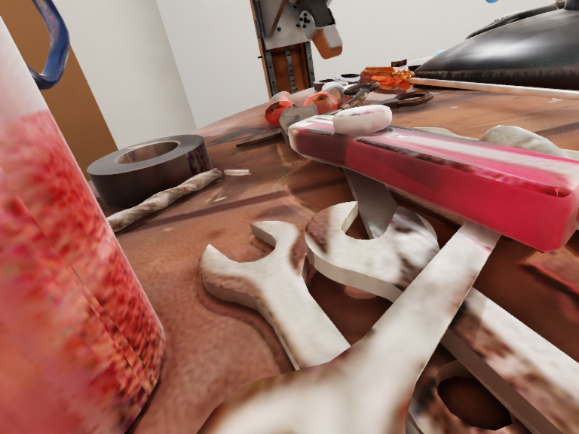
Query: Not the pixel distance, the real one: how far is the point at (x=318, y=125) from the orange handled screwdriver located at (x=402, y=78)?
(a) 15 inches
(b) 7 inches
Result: b
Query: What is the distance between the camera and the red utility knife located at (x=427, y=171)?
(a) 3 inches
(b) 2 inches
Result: a
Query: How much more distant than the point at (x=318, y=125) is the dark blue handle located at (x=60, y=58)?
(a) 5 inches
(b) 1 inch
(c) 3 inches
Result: c
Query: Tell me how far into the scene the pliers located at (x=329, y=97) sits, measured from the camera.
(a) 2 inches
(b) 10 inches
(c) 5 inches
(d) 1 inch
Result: b
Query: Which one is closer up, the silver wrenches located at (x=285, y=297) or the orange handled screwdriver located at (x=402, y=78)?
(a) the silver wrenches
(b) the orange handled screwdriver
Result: a
